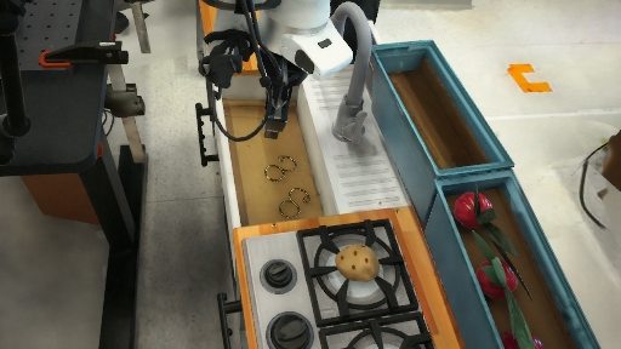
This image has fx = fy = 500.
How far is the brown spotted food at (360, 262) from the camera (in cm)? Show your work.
Real span ≈ 5.3 cm
Opposite edges: (338, 270), (376, 257)
Span in pixels = √((376 − 338)² + (270 − 257)²) = 40 px
Distance = focal length × real span / span in pixels = 500 × 5.3 / 40 = 66.2 cm
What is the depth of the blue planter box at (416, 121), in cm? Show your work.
Real span ≈ 14.2 cm
Opposite edges: (385, 142), (466, 90)
Span in pixels = √((466 − 385)² + (142 − 90)²) = 96 px
Distance = focal length × real span / span in pixels = 500 × 14.2 / 96 = 74.0 cm
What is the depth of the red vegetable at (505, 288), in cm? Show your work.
Real span ≈ 3.2 cm
Opposite edges: (490, 298), (516, 281)
Span in pixels = √((516 − 490)² + (298 − 281)²) = 31 px
Distance = focal length × real span / span in pixels = 500 × 3.2 / 31 = 51.6 cm
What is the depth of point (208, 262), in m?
1.314
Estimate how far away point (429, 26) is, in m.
2.036
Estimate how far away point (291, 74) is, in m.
0.646
